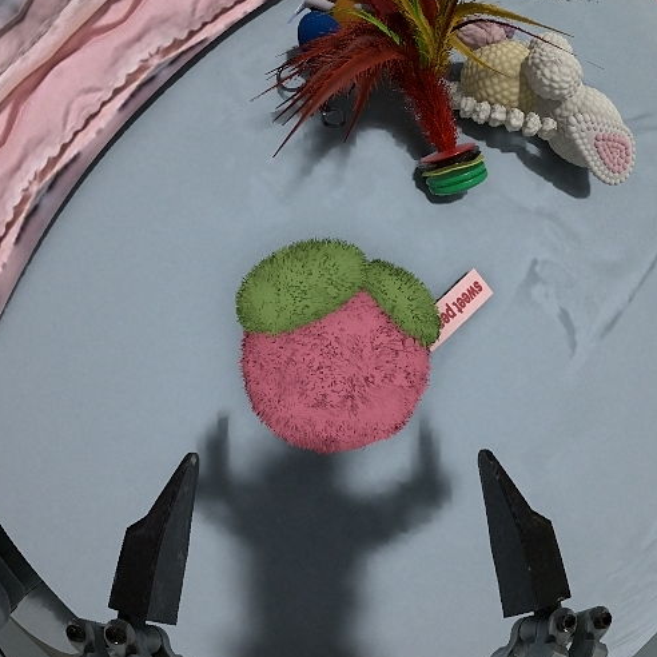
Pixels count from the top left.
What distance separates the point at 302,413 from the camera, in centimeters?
14 centimeters
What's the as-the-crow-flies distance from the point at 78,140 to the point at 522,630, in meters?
0.32 meters
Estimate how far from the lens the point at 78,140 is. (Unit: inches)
6 inches
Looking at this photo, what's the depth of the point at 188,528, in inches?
4 inches
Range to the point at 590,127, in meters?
0.11 meters
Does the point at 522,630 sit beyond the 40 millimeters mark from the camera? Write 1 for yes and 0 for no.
1
